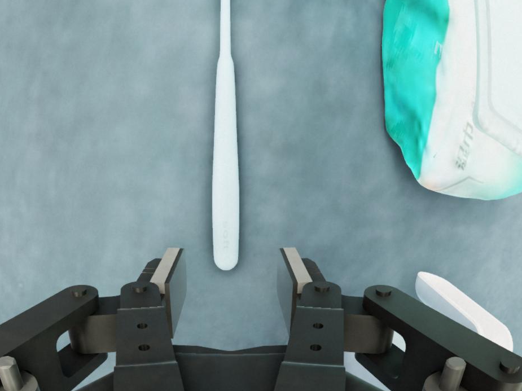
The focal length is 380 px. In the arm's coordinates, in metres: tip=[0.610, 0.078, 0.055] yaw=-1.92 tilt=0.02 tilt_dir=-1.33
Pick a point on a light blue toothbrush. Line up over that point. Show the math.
Light blue toothbrush: pixel (228, 168)
Spot straight below the gripper: (230, 235)
Error right in the picture ≈ -0.002 m
Error up in the picture ≈ 0.037 m
Picture right, in the arm's axes = (cos(yaw), sin(yaw)) = (cos(-1.92), sin(-1.92)) = (-0.342, -0.940)
Picture up, in the arm's axes = (-sin(yaw), cos(yaw)) = (0.940, -0.342)
Move = error right × picture right + error up × picture up = -0.002 × (-0.342, -0.940) + 0.037 × (0.940, -0.342) = (0.035, -0.011) m
Target = tip + move = (0.610, 0.078) + (0.035, -0.011) = (0.645, 0.067) m
Distance to move = √(0.035² + (-0.011)²) = 0.037 m
Lined up already (within 0.02 m)? 0.037 ≥ 0.02, so no
